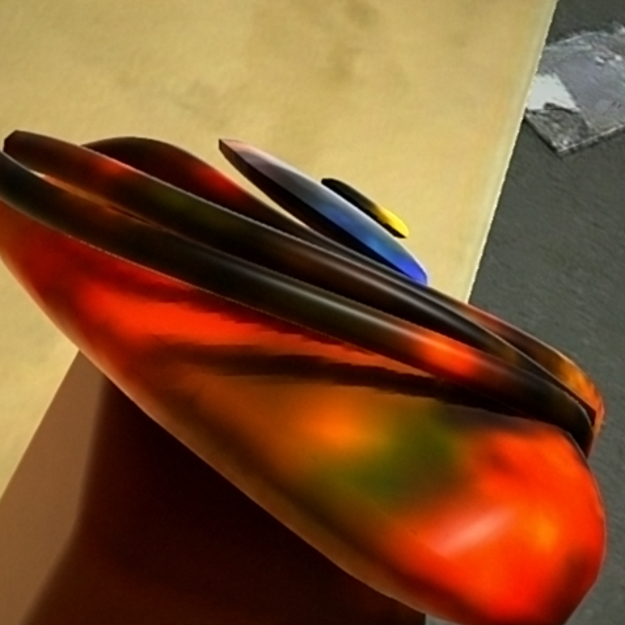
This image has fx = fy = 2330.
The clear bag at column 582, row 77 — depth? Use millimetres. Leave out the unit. 2356
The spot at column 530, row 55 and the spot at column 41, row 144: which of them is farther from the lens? spot at column 530, row 55
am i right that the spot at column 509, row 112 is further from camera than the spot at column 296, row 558 yes
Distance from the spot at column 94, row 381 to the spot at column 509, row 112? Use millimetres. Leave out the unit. 257
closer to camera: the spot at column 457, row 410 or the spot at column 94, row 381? spot at column 457, row 410
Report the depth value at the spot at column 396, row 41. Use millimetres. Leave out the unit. 601
